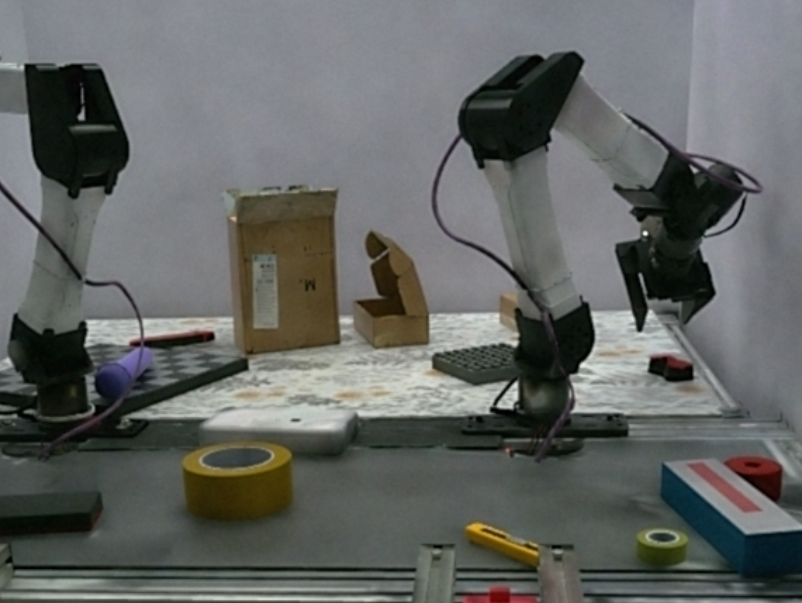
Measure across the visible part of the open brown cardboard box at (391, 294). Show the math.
Actual size ≈ 18.1 cm
Edge pixels: (391, 238), (391, 347)
Size in pixels = 347 - 238 = 109 px
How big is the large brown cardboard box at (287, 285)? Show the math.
Actual size ≈ 28.3 cm
Edge pixels: (279, 186), (293, 350)
Size in pixels = √((293 - 279)² + (350 - 186)²) = 165 px
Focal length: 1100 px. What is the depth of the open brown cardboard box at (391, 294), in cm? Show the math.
Distance = focal length · actual size / size in pixels = 1100 · 18.1 / 109 = 182.7 cm
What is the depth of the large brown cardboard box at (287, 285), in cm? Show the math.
Distance = focal length · actual size / size in pixels = 1100 · 28.3 / 165 = 188.7 cm
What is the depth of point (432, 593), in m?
0.865
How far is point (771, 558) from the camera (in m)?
0.930
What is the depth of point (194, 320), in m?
2.116
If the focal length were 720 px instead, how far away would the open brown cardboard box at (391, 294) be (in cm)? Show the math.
Distance = focal length · actual size / size in pixels = 720 · 18.1 / 109 = 119.6 cm
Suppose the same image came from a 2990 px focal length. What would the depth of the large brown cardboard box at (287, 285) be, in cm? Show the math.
Distance = focal length · actual size / size in pixels = 2990 · 28.3 / 165 = 512.8 cm
